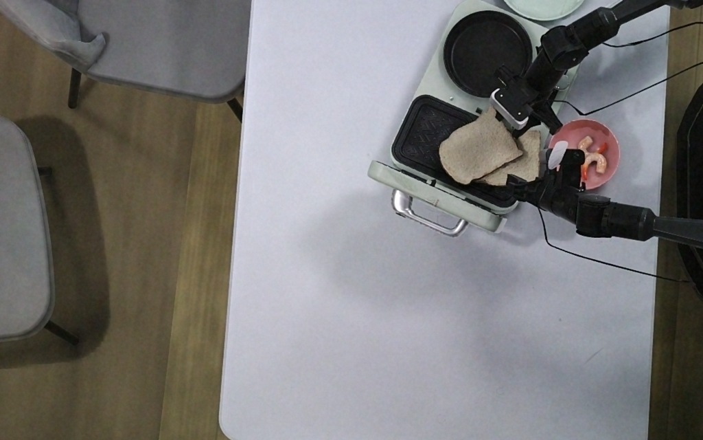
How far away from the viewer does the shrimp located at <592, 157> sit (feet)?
14.8

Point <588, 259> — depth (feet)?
14.1

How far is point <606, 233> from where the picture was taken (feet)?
13.5

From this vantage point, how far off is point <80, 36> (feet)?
16.1

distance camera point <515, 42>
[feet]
14.8

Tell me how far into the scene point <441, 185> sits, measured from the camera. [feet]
14.7

